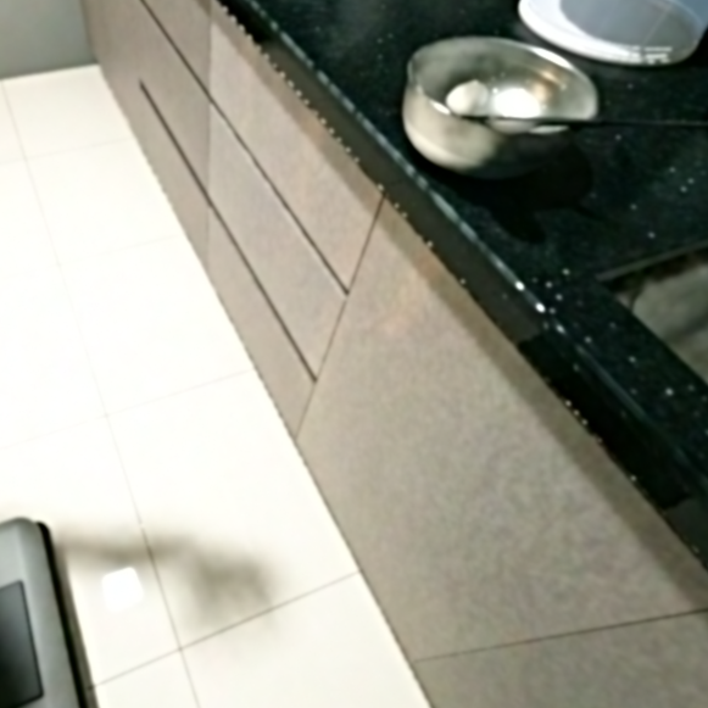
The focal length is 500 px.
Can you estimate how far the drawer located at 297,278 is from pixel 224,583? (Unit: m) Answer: About 0.687 meters
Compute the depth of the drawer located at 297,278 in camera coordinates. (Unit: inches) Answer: About 36.9 inches
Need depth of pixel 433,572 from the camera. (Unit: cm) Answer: About 82.3 centimeters
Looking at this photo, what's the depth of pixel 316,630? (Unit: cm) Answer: About 105.0 centimeters
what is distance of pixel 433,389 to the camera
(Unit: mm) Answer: About 697 millimeters
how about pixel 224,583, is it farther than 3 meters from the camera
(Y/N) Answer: N
